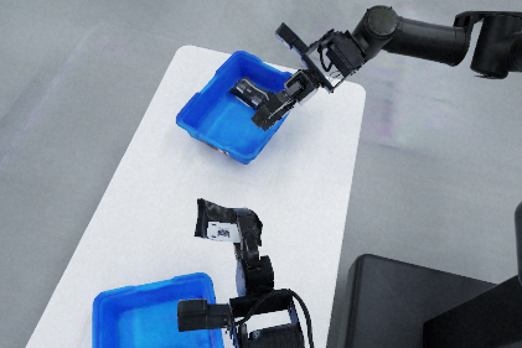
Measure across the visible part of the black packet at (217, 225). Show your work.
Real size ≈ 7.0 cm
Edge pixels: (216, 241), (220, 205)
Size in pixels = √((220 - 216)² + (241 - 205)²) = 36 px
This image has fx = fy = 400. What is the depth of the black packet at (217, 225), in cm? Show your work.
Depth = focal length · real size / size in pixels = 400 · 7.0 / 36 = 77.8 cm
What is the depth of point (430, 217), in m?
1.889
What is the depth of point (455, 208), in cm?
192.3
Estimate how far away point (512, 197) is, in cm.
198.0
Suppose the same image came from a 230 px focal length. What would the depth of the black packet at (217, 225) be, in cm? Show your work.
Depth = focal length · real size / size in pixels = 230 · 7.0 / 36 = 44.7 cm
